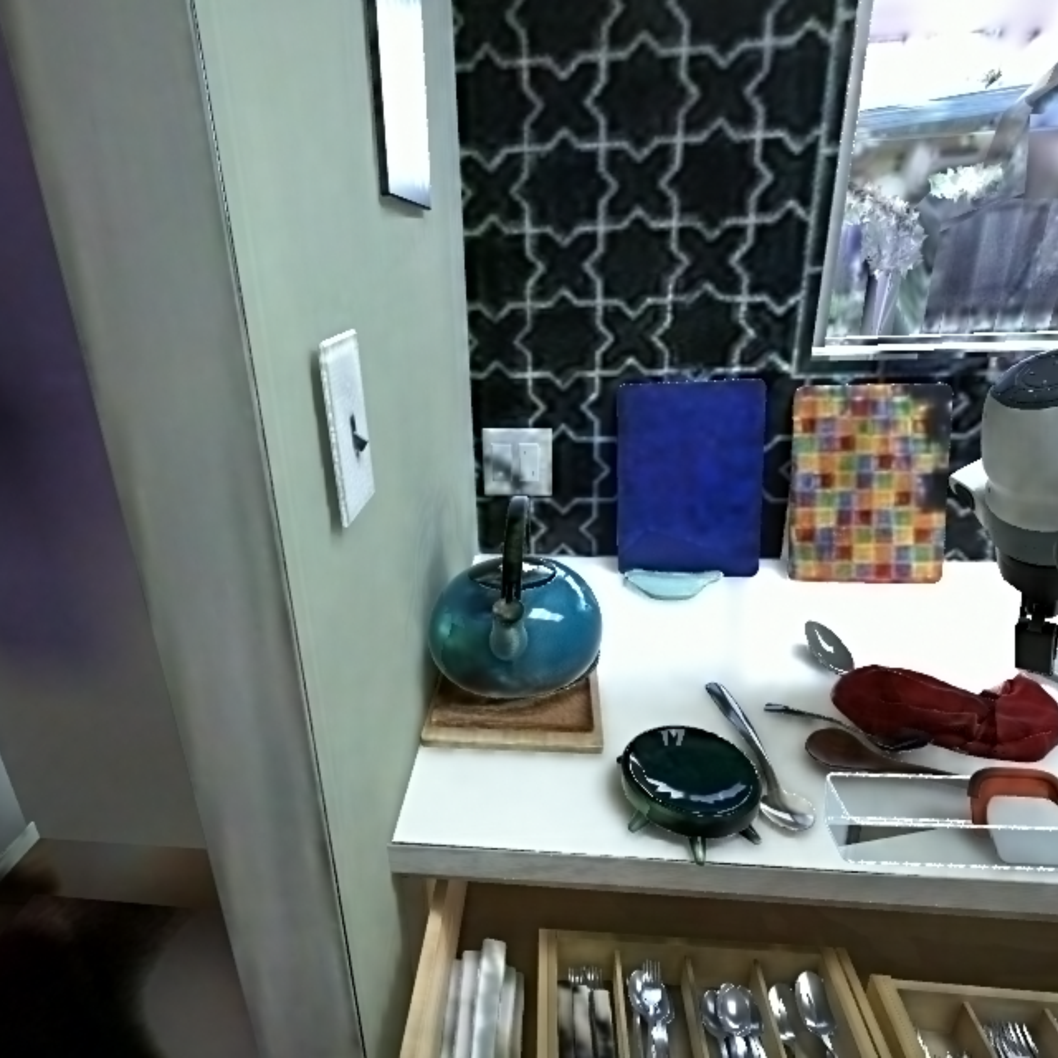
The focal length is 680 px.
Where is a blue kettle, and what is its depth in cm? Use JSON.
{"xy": [548, 632], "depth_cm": 73.4}
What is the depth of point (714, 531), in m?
1.109
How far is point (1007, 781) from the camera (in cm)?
60.8
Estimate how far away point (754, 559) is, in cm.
110.8
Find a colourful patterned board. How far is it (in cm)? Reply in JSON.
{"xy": [900, 443], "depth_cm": 105.0}
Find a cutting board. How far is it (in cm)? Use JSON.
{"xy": [665, 523], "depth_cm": 111.6}
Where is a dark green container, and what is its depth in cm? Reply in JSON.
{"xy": [670, 767], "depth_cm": 67.9}
